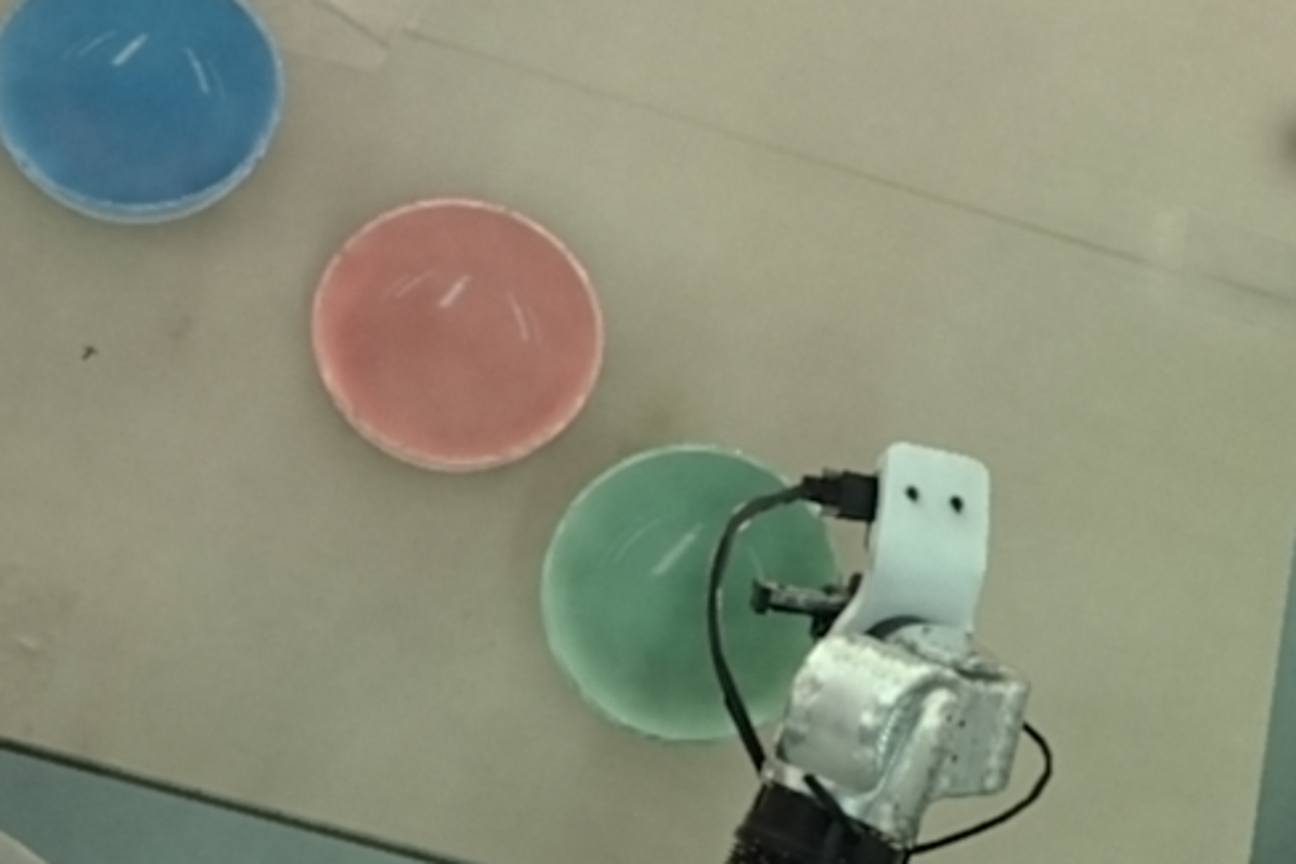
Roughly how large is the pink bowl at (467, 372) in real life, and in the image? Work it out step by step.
Physical size: about 13.3 cm
Edge pixels: (355, 233), (556, 434)
Size in the image = sqrt((556 - 355)^2 + (434 - 233)^2) = 284 px
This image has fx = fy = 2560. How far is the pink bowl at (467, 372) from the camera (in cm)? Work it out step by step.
Distance = focal length * physical size / size in the image = 2560 * 13.3 / 284 = 119.9 cm
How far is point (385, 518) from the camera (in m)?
1.204
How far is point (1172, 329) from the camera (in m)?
1.350
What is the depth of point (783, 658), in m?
1.169
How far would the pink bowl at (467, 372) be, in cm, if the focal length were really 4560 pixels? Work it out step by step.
Distance = focal length * physical size / size in the image = 4560 * 13.3 / 284 = 213.5 cm
